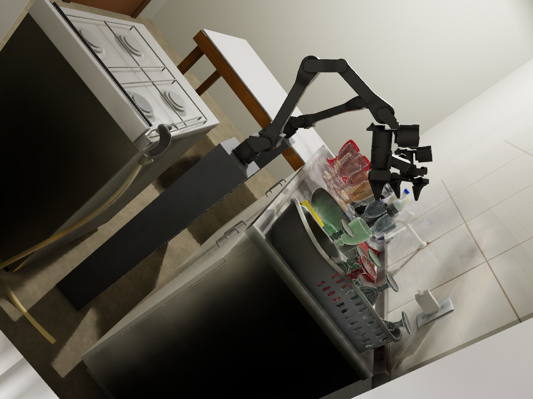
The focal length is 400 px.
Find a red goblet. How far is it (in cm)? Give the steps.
Position in the image: (364, 260)
Endpoints: (355, 279), (371, 263)
Apparent size = √((371 − 355)² + (279 − 263)²) = 23 px
True size ≈ 6.5 cm
Depth = focal length × true size / apparent size = 400 × 6.5 / 23 = 113.0 cm
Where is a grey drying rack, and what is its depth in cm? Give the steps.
Position in the image: (288, 235)
Endpoints: (280, 214), (381, 345)
Apparent size = √((381 − 280)² + (345 − 214)²) = 165 px
True size ≈ 45.0 cm
Depth = focal length × true size / apparent size = 400 × 45.0 / 165 = 109.1 cm
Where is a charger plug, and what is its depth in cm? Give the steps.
Position in the image: (429, 306)
Endpoints: (418, 289), (434, 312)
Apparent size = √((434 − 418)² + (312 − 289)²) = 28 px
True size ≈ 8.5 cm
Depth = focal length × true size / apparent size = 400 × 8.5 / 28 = 121.4 cm
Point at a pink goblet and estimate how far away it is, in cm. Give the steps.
Position in the image: (352, 165)
Endpoints: (326, 184), (356, 161)
Apparent size = √((356 − 326)² + (184 − 161)²) = 38 px
True size ≈ 18.4 cm
Depth = focal length × true size / apparent size = 400 × 18.4 / 38 = 193.7 cm
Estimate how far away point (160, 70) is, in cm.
150.7
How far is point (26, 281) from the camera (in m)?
1.54
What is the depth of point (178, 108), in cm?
141.2
